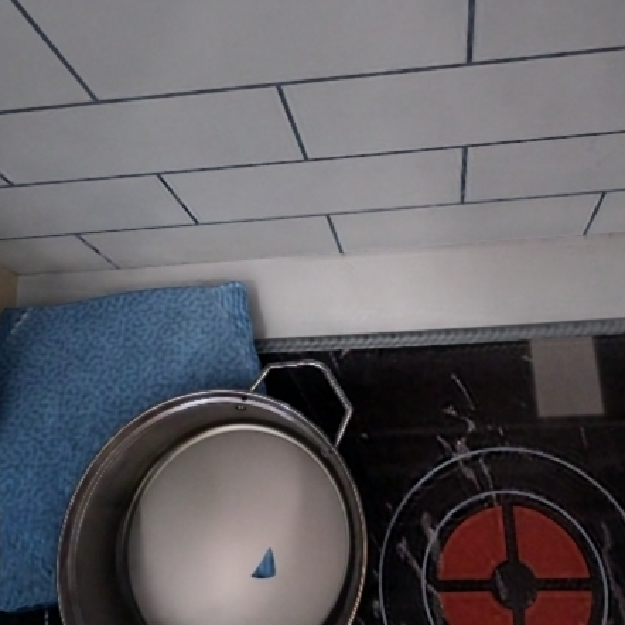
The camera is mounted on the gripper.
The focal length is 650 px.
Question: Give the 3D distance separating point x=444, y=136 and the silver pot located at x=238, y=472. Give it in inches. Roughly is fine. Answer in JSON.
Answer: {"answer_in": 5}

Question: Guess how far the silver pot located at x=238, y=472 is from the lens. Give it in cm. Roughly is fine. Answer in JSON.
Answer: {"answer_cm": 24}

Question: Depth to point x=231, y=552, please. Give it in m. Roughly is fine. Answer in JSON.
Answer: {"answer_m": 0.23}

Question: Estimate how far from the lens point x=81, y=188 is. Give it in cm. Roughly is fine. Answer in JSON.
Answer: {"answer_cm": 22}

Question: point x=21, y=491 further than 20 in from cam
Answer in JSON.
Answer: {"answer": false}

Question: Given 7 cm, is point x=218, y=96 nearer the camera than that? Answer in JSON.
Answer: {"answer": false}

